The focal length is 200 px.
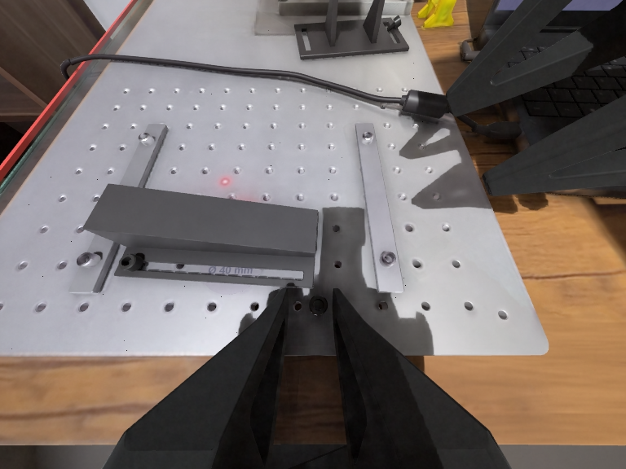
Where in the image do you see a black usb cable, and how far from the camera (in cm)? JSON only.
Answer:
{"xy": [427, 100], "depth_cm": 16.7}

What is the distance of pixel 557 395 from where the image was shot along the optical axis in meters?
0.111

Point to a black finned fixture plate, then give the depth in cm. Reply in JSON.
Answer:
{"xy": [359, 40], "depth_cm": 22.9}

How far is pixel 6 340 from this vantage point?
11.1 cm

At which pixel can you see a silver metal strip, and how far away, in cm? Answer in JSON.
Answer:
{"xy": [385, 243], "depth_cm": 12.9}

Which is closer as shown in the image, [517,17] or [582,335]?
[517,17]

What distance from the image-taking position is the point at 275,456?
0.543 metres

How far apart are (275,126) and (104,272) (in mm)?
164

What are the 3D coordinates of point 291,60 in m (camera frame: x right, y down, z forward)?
(-0.024, -0.191, 0.221)

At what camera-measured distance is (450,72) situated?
23.2 cm

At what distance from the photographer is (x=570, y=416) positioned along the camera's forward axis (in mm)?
108

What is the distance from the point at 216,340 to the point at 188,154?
5.71 inches

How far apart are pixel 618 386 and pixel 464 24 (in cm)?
40.7

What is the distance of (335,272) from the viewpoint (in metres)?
0.126

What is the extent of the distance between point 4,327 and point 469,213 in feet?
0.965

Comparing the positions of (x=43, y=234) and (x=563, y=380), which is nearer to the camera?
(x=563, y=380)

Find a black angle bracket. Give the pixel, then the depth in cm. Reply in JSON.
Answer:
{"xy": [211, 223], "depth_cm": 11.5}

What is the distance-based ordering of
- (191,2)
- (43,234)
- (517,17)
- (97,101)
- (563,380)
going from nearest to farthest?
(517,17)
(563,380)
(43,234)
(97,101)
(191,2)

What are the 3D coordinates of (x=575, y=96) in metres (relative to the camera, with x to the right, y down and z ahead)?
(0.240, -0.126, 0.184)

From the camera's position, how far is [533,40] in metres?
0.220

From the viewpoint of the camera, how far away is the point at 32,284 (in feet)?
0.405
